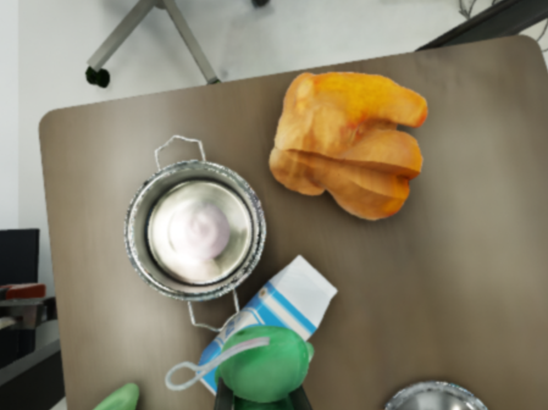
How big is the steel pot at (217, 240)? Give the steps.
Physical size ≈ 9.9 cm
Edge pixels: (149, 285), (244, 179)
Apparent size = √((244 - 149)² + (285 - 179)²) = 142 px
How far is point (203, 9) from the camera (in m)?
1.04
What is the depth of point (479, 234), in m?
0.24
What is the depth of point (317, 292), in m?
0.21
